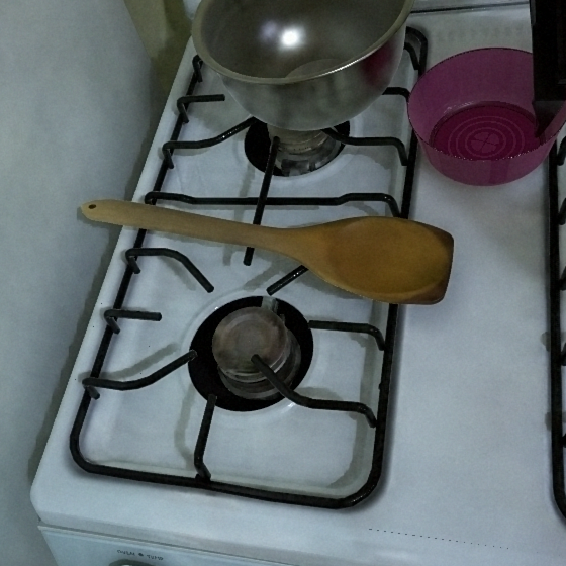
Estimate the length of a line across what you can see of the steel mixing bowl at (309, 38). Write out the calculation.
Actual size ≈ 16.3 cm
Opposite edges: (193, 39), (404, 39)
Apparent size = 404 − 193 = 211 px
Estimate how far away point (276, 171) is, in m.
0.741
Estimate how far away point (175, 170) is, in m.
0.681
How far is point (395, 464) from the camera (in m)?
0.464
